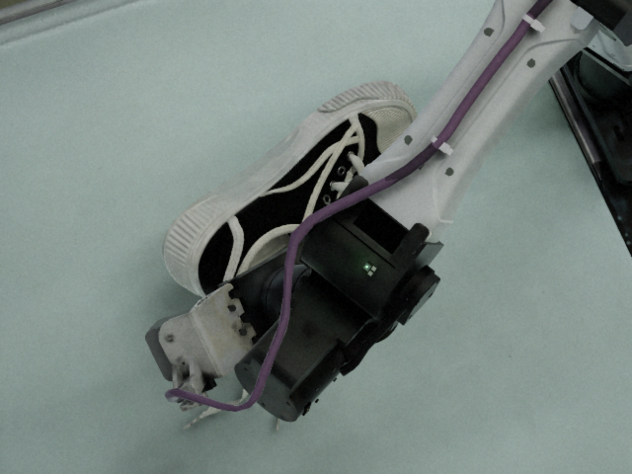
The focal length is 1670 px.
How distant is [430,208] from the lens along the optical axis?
3.522 ft

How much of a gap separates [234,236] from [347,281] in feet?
0.77

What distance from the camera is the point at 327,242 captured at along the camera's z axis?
1092 millimetres

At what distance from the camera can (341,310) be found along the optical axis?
1128 mm

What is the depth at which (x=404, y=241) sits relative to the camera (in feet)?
3.53

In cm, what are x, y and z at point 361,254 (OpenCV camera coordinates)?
(3.0, 1.1, 108.5)

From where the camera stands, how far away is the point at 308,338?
111.7 cm

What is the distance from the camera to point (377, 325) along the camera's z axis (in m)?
1.16

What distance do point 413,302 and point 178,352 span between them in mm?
200

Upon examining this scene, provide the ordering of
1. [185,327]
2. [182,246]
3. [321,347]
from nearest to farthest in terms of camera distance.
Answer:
[321,347]
[185,327]
[182,246]

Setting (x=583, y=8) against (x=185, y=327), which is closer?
(x=583, y=8)

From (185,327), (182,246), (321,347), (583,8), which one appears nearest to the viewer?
(583,8)

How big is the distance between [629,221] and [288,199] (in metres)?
0.33

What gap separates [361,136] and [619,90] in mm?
248

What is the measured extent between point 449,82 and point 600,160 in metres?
0.45

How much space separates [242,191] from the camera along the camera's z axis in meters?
1.34

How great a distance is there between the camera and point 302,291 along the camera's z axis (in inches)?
44.53

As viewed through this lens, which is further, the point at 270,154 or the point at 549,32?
the point at 270,154

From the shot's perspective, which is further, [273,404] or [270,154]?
[270,154]

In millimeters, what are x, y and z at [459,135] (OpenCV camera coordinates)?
(92, -65, 1068)

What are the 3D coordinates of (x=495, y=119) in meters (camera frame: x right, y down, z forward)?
(0.115, -0.075, 1.065)

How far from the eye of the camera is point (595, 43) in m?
1.29

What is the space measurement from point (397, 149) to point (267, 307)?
0.20m
